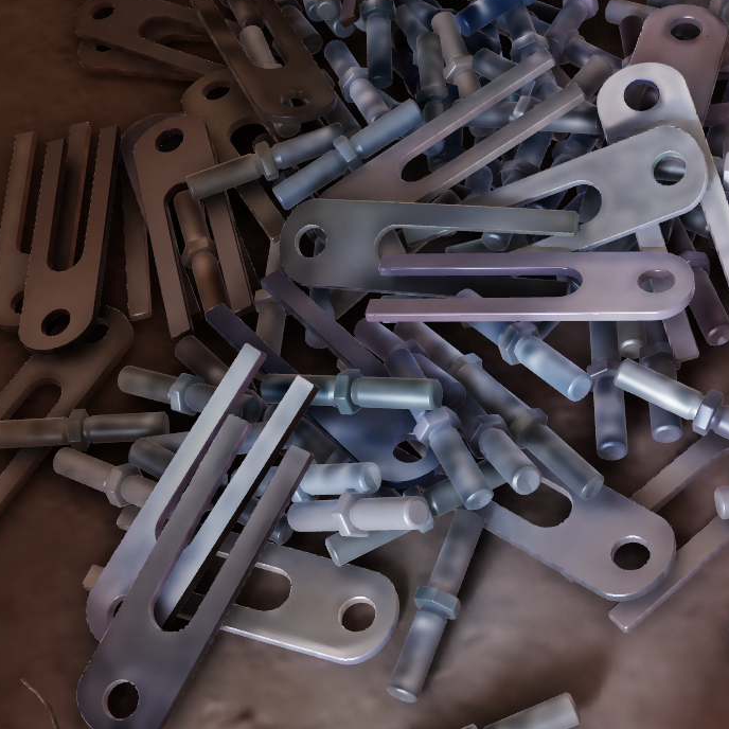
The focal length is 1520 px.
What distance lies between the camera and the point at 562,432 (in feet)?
1.342

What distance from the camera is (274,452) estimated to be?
1.290 ft

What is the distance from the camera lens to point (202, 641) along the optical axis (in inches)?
15.08

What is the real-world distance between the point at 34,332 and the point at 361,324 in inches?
4.06

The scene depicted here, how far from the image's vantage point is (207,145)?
0.484 meters

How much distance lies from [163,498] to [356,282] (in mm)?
82

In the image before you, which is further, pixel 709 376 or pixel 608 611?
pixel 709 376

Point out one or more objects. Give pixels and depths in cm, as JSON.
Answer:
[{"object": "brown forked plate", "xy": [165, 177], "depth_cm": 48.2}]

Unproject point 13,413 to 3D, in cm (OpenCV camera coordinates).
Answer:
(-10.4, 1.5, 45.4)

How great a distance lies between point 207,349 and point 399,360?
66mm

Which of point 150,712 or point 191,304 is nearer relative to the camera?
point 150,712

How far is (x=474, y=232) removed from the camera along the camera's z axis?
45.8cm

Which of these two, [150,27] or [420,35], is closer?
[420,35]

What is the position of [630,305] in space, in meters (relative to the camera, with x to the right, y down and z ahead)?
(0.069, -0.015, 0.392)

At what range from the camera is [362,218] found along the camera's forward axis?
43.4 cm

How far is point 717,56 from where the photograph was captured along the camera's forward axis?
1.461 feet

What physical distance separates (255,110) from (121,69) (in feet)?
0.276

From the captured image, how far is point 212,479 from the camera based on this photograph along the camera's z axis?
0.397 metres
